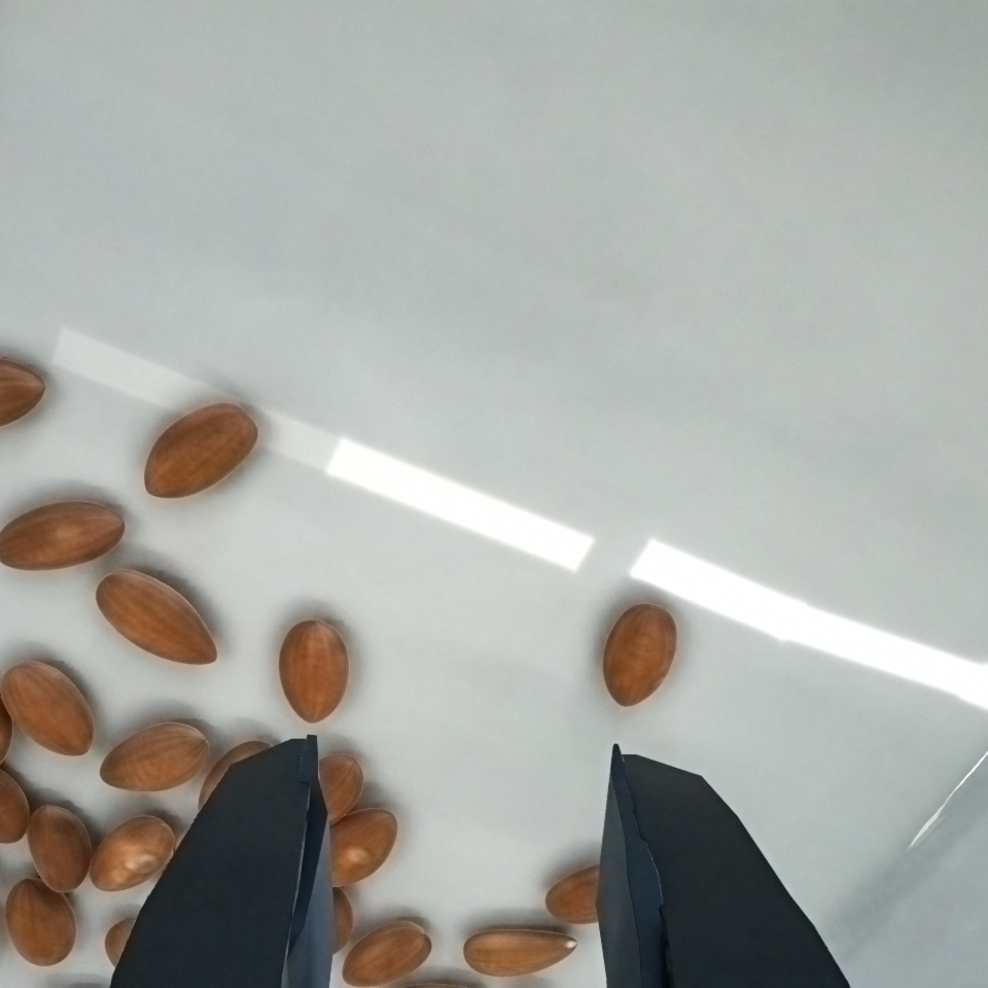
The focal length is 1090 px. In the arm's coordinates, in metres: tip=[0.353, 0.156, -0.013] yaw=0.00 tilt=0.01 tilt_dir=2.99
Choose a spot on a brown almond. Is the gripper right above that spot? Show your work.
Brown almond: at (323, 657)
Spot straight below the gripper: (455, 599)
Gap right in the image ≈ -0.021 m
Gap up in the image ≈ -0.007 m
Image right, in the arm's axes = (cos(yaw), sin(yaw)) = (cos(0.00), sin(0.00)) = (1.000, 0.000)
Image up, in the arm's axes = (-sin(yaw), cos(yaw)) = (0.000, 1.000)
Move = gap right × image right + gap up × image up = -0.021 × (1.000, 0.000) + (-0.007) × (0.000, 1.000) = (-0.021, -0.007) m
New position = tip + move = (0.353, 0.156) + (-0.021, -0.007) = (0.332, 0.149) m
Length of the move = √((-0.021)² + (-0.007)²) = 0.022 m
Lined up (within 0.02 m)? 0.022 ≥ 0.02, so no
